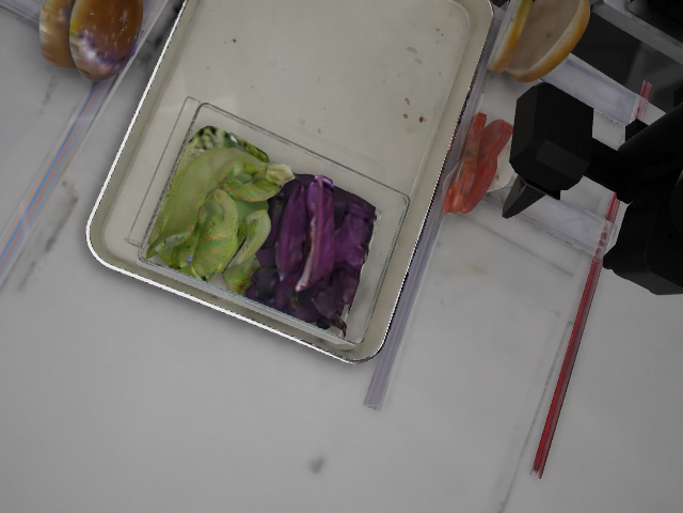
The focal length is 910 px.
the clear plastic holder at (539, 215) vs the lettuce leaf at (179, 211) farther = clear plastic holder
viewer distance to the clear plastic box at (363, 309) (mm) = 733
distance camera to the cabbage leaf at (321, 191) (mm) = 742
